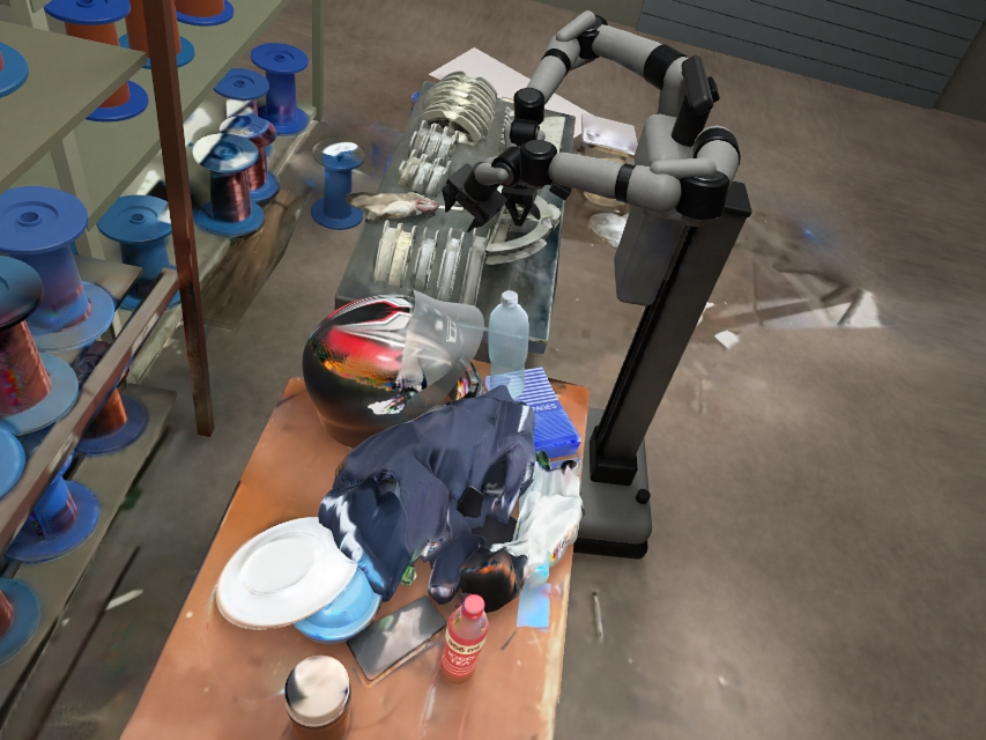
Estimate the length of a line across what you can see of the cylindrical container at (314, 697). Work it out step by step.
Actual span ≈ 9.4 cm
Endpoints: (284, 697), (351, 697)
Span in the image = 351 − 284 = 67 px
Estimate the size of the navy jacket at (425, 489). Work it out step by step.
Actual span ≈ 45.0 cm
Endpoints: (364, 574), (501, 385)
Span in the image = √((501 − 364)² + (574 − 385)²) = 233 px
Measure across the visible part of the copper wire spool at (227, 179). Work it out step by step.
Actual span ≈ 36.1 cm
Endpoints: (224, 134), (233, 237)
Span in the image = √((233 − 224)² + (237 − 134)²) = 103 px
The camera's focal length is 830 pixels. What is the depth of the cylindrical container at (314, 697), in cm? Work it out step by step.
Depth = focal length × actual span ÷ span in the image = 830 × 9.4 ÷ 67 = 116.4 cm
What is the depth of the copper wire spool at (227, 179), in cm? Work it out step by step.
Depth = focal length × actual span ÷ span in the image = 830 × 36.1 ÷ 103 = 290.9 cm
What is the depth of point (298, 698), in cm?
114.2
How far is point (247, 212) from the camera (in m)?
3.031
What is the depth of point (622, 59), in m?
1.830
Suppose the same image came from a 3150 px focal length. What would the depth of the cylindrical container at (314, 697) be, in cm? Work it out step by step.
Depth = focal length × actual span ÷ span in the image = 3150 × 9.4 ÷ 67 = 441.9 cm
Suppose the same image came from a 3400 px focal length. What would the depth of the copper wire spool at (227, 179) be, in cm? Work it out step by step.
Depth = focal length × actual span ÷ span in the image = 3400 × 36.1 ÷ 103 = 1191.7 cm
